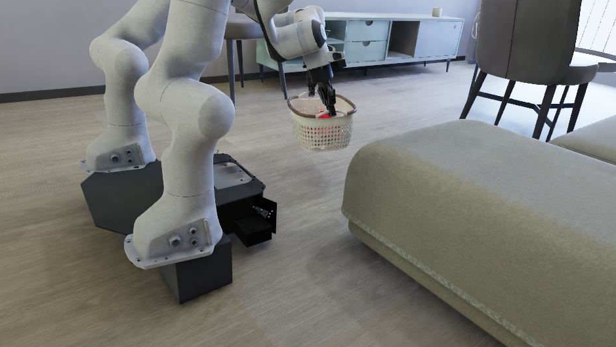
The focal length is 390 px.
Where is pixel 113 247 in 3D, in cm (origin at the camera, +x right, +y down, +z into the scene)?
(-55.5, 21.0, 113.6)

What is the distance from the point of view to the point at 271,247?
1183 millimetres

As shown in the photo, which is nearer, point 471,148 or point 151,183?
point 471,148

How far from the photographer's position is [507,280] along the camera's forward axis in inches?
31.06

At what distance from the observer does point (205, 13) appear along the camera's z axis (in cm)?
75.0

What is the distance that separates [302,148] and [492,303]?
1.191 meters

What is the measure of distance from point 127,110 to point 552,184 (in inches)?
46.13

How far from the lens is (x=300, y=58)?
9.814 feet

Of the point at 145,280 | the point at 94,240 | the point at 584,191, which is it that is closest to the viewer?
the point at 584,191

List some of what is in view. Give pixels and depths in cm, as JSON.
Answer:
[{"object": "chair", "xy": [521, 50], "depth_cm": 160.4}]

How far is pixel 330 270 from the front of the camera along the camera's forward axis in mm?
1106

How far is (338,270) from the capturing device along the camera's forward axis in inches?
43.64

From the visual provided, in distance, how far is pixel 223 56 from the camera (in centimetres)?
278.5

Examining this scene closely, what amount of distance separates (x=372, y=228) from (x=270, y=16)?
63.2cm

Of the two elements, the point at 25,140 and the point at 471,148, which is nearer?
the point at 471,148

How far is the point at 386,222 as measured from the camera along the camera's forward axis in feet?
3.371

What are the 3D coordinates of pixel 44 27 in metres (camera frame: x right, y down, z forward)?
(-1.395, -0.770, 2.126)

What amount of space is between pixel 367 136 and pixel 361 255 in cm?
101.9
